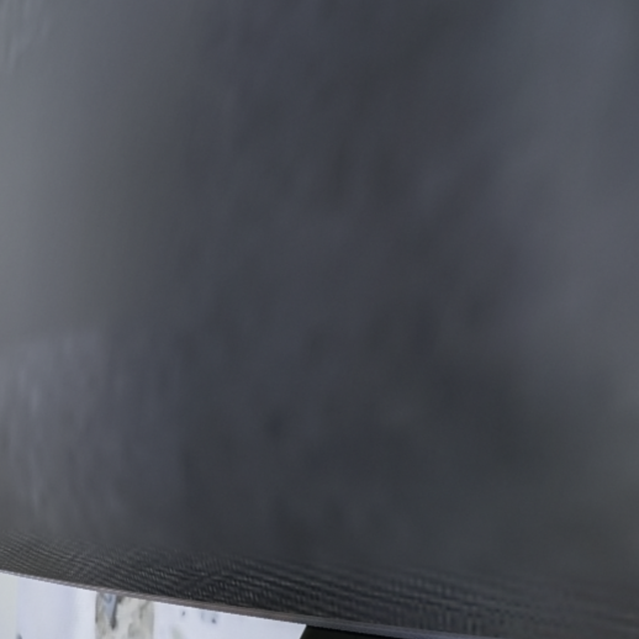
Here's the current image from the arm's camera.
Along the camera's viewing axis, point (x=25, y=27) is 124mm out.
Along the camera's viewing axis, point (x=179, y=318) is 83mm out.
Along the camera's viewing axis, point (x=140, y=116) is 94mm out.
